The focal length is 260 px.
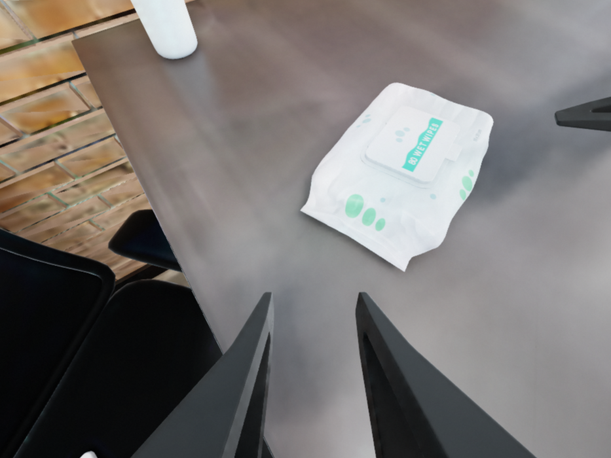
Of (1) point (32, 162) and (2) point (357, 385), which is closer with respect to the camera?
(2) point (357, 385)

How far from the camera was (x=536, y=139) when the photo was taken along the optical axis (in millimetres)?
307

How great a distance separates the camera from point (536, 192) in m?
0.27

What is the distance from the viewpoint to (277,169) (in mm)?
290

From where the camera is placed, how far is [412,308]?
8.67 inches

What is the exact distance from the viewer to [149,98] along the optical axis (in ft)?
1.14

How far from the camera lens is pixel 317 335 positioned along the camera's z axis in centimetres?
21.1

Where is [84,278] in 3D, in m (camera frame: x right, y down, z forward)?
(-0.444, 0.100, 0.515)

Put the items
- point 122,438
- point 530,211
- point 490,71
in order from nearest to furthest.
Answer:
point 530,211 < point 490,71 < point 122,438

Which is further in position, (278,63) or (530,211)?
(278,63)

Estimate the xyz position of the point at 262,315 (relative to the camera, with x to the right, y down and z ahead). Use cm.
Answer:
(-1.5, 3.0, 8.9)

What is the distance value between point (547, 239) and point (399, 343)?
0.26m

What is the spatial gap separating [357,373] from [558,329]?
16.7 cm

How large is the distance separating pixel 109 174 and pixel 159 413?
53.2cm

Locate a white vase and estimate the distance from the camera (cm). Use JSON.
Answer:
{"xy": [173, 40], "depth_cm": 36.2}

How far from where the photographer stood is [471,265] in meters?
0.24

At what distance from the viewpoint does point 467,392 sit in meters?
0.19

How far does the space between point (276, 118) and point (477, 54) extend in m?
0.30
